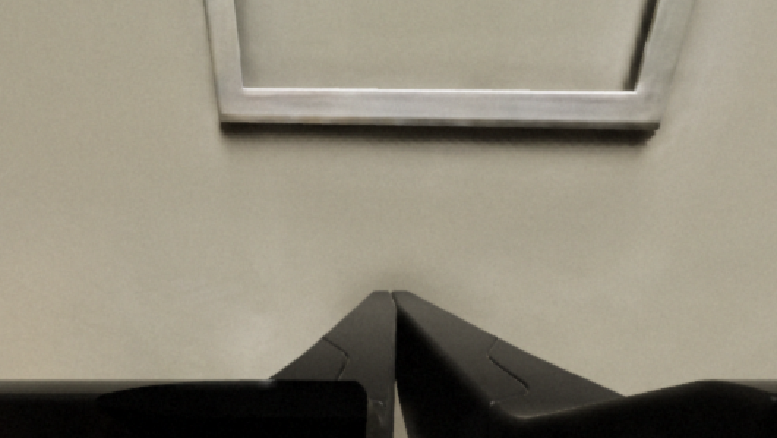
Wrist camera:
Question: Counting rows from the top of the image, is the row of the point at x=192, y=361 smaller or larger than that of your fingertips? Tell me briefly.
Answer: The row number is larger for the point at x=192, y=361.

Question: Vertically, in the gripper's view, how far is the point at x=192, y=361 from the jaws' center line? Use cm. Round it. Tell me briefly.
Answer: 2 centimeters down relative to the gripper axis.

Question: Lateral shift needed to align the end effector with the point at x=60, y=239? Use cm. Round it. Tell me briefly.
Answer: Probably 9 centimeters left.

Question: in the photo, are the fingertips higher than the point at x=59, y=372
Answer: Yes.

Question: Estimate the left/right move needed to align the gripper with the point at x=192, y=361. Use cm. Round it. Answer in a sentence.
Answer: It comes to 6 centimeters left.

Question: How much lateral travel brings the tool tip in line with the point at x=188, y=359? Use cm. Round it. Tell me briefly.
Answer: Should be 6 centimeters left.

